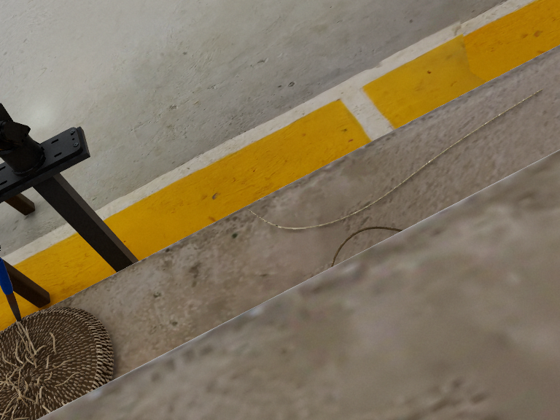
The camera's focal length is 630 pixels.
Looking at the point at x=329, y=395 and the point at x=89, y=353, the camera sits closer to the point at x=329, y=395.
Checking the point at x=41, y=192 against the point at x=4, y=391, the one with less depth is the point at x=4, y=391.
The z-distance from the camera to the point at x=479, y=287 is 0.358 metres.
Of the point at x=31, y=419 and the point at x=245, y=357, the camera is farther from the point at x=31, y=419.
